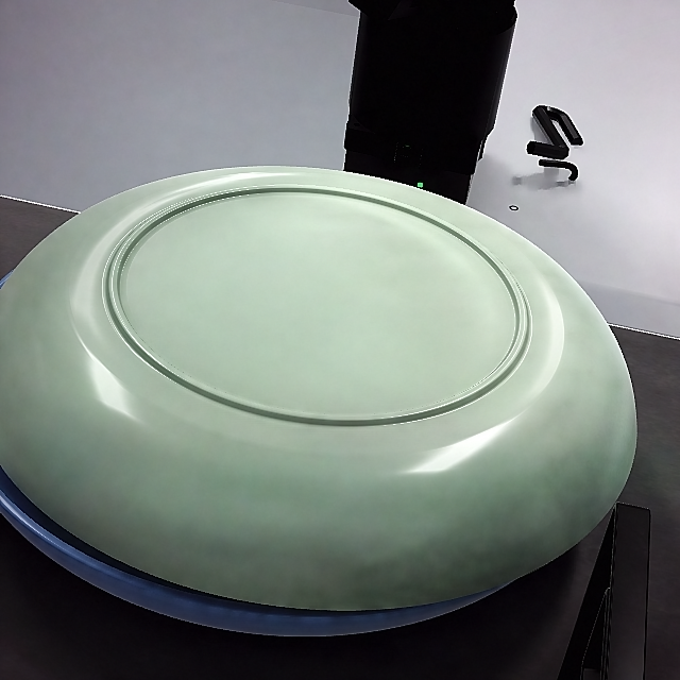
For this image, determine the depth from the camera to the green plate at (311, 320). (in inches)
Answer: 14.9
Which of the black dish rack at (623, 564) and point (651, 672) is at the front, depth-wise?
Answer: black dish rack at (623, 564)
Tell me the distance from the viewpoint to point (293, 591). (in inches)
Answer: 12.7
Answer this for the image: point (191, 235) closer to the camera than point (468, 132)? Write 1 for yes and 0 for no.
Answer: 1
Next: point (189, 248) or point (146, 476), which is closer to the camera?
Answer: point (146, 476)
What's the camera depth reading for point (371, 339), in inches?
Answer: 14.7
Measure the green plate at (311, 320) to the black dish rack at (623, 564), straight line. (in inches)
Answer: 5.0
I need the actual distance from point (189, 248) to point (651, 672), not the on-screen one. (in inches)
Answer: 7.0
